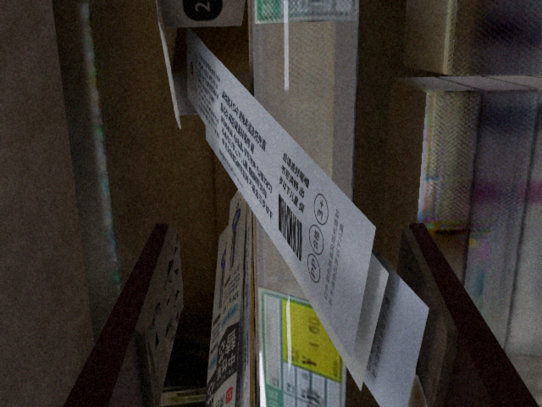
camera depth of the surface at (389, 287):
12 cm
point-to-point distance the surface at (389, 287)–the surface at (466, 259):
21 cm
the surface at (85, 387) depth:
9 cm
the surface at (136, 279) distance from viewpoint:
11 cm
the surface at (85, 387)–the surface at (136, 279) distance:
3 cm
point-to-point distance the surface at (402, 405)–the surface at (161, 268):
6 cm
viewer distance to the surface at (167, 303):
12 cm
